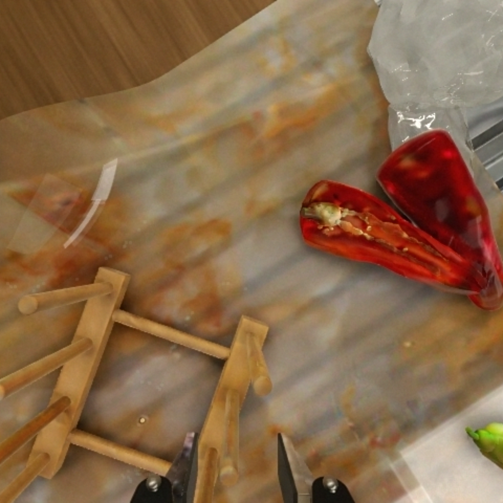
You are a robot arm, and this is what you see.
<question>State whether the long red pepper at (443,187) appears left or right of the gripper.</question>
<answer>right</answer>
<question>how much left or right till im lined up with the cut red pepper at (389,245)</question>
<answer>4.5 in to the right</answer>
<question>the move, not forward, that aims the claw at pixel (39,268)?</question>
<answer>5.9 in to the left and 3.3 in up</answer>
<question>How do I reposition the tool tip sideways and up or down so it's aimed at pixel (408,160)?</question>
<answer>4.7 in to the right and 6.2 in up</answer>
<question>Quick one: gripper-relative move to pixel (486,157), all three components?</question>
<answer>8.1 in to the right, 6.9 in up and 4.3 in forward</answer>
